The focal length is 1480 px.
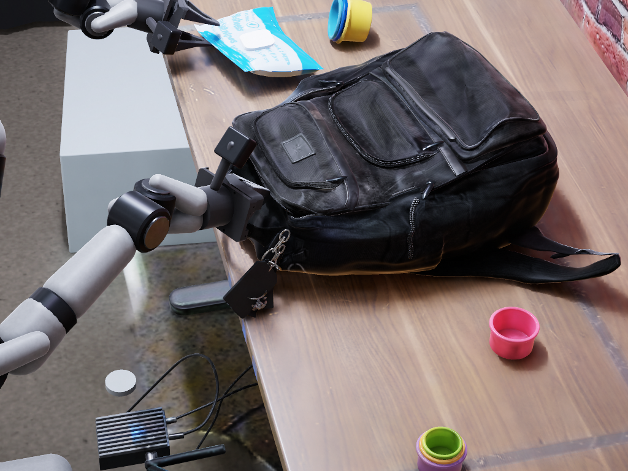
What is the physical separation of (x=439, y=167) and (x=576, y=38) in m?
0.653

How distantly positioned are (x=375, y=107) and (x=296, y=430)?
53.7 cm

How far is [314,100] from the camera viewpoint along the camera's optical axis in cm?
221.9

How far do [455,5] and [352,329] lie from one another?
33.86 inches

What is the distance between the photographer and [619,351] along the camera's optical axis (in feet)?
6.597

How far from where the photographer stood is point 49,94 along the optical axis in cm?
387.9

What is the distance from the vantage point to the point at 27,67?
3.970 meters

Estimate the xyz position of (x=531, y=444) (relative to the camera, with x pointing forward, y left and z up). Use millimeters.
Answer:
(1880, -277, -266)

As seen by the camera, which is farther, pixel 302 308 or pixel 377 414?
pixel 302 308

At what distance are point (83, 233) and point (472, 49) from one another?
4.639 feet

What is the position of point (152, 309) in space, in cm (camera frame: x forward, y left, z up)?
(328.4, 36.0, -16.5)

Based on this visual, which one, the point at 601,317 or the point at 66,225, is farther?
the point at 66,225

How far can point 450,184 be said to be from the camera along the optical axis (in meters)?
2.061

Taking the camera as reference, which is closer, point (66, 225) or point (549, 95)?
point (549, 95)

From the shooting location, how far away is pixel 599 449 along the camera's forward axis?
1.878 metres

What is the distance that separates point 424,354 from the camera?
78.51 inches

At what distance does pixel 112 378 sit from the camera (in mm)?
2686
